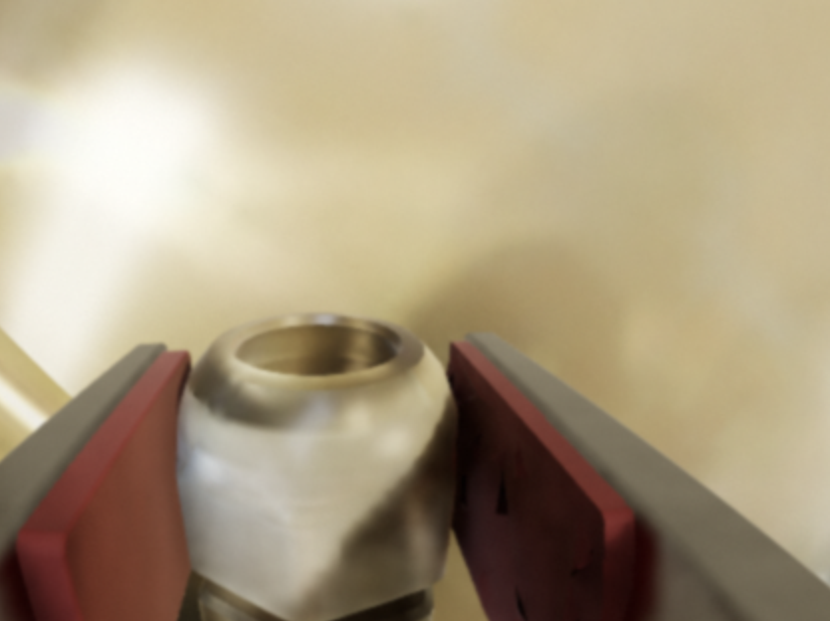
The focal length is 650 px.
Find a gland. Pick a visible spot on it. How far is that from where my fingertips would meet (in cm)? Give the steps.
Where the fingertips would meet: pixel (318, 431), depth ≈ 7.6 cm
Gland: pixel (343, 538), depth ≈ 5.7 cm
Ahead = object depth - fingertip depth = 5.7 - 7.6 = -1.9 cm
Right of the fingertips ≈ 0.2 cm
Down from the fingertips ≈ 0.9 cm
Straight-line distance = √(ahead² + right² + down²) = √((-1.9)² + 0.2² + 0.9²) = 2.1 cm
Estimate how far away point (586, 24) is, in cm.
7.2
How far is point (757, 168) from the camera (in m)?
0.07
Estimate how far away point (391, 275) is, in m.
0.09
